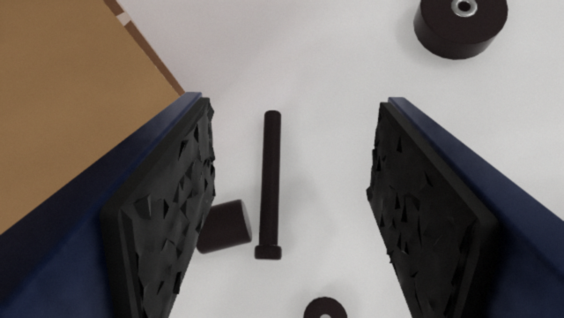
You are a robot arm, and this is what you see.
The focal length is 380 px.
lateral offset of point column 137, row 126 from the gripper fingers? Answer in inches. left by 1.8 inches
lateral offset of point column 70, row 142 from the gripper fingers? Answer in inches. left by 2.3 inches
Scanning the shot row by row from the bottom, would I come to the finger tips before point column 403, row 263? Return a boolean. false
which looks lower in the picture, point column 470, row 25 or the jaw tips the jaw tips
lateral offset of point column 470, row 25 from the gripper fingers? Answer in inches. right by 2.2 inches
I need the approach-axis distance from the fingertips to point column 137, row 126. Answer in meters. 0.020 meters
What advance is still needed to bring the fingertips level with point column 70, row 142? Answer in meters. 0.007 meters
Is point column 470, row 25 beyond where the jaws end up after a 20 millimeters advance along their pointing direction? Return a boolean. true
